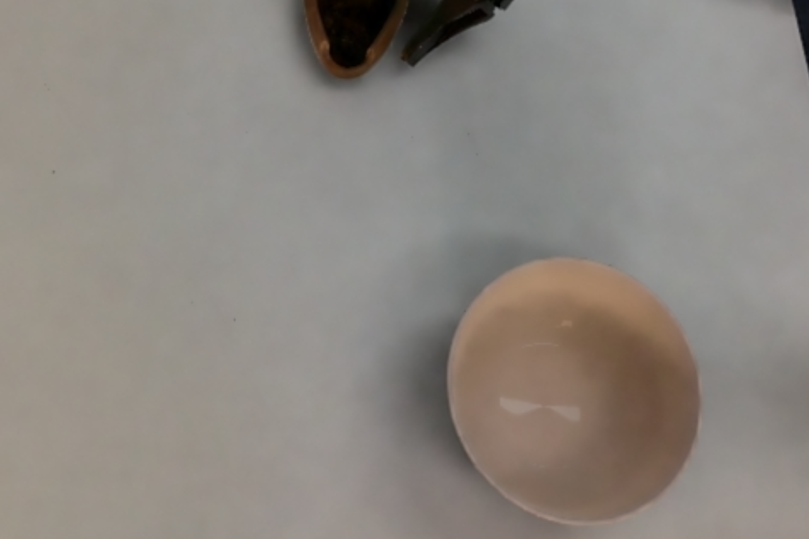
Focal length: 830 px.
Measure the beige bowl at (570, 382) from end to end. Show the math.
Real size ≈ 14.8 cm
Edges: (478, 294), (671, 487)
Apparent size = √((671 - 478)² + (487 - 294)²) = 273 px
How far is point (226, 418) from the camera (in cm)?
47.2
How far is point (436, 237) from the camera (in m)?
0.555
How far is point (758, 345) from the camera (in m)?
0.576
